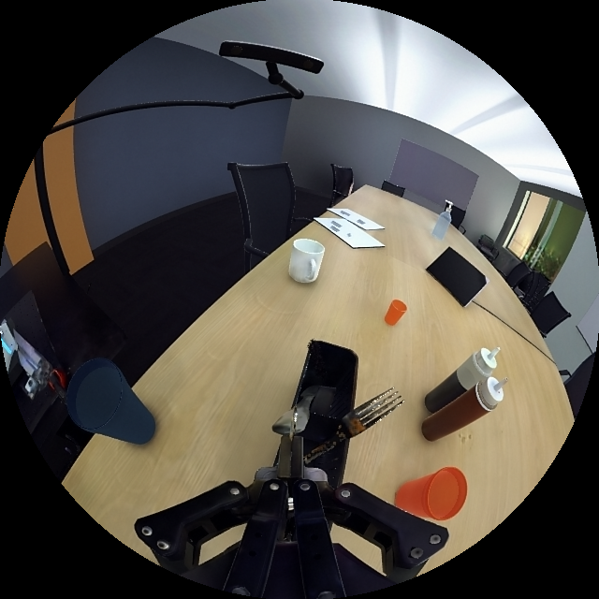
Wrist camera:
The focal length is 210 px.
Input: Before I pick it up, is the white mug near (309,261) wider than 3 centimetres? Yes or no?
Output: yes
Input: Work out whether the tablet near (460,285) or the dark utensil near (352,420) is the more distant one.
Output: the tablet
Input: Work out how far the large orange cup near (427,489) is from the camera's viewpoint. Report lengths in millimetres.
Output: 133 millimetres
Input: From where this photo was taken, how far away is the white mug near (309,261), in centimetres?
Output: 48 centimetres
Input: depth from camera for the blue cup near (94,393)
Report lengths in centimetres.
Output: 15 centimetres
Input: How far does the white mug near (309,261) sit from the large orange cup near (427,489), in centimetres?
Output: 48 centimetres
